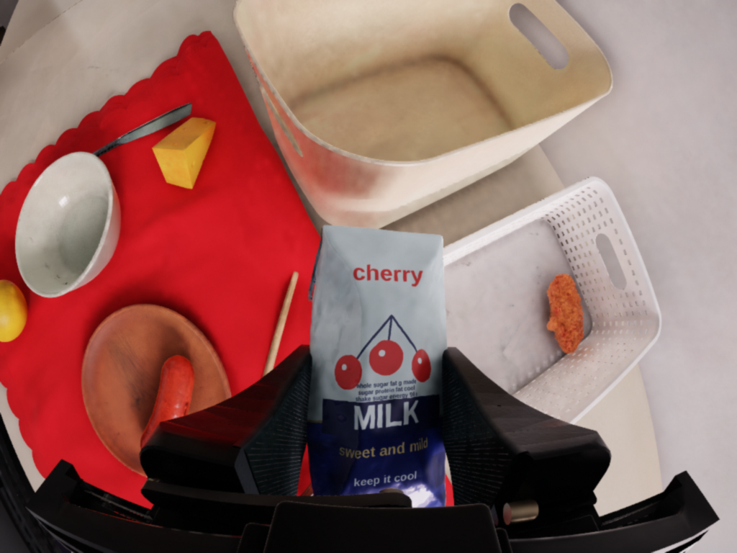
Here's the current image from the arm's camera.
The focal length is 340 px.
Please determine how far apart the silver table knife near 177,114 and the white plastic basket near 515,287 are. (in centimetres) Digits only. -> 36.3
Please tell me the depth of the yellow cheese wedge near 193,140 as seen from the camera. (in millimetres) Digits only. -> 233
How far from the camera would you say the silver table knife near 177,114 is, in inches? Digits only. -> 10.5
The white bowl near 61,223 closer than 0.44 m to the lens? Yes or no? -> Yes
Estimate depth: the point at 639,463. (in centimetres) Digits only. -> 27.6
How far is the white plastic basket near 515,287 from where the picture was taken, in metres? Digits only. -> 0.283
